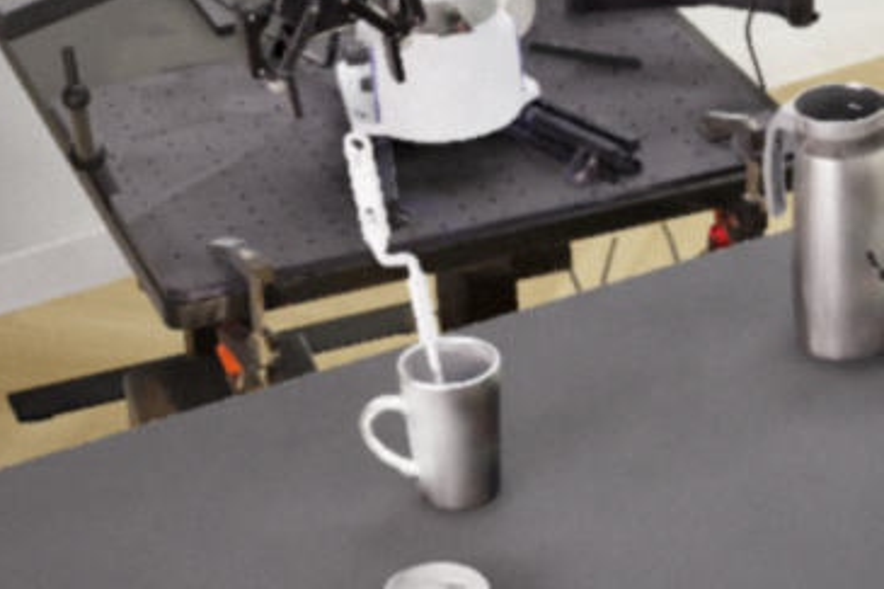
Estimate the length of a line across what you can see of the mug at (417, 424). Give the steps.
Physical size ≈ 11.8 cm
Edges: (359, 424), (500, 424)
Size in the image = 500 - 359 = 141 px
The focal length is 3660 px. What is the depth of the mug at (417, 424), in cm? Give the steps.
Distance from the camera = focal length × physical size / size in the image = 3660 × 11.8 / 141 = 306.3 cm
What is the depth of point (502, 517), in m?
3.031
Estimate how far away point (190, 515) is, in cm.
308.5
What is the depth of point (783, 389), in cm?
317.1
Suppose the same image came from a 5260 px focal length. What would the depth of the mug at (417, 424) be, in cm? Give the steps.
Distance from the camera = focal length × physical size / size in the image = 5260 × 11.8 / 141 = 440.2 cm
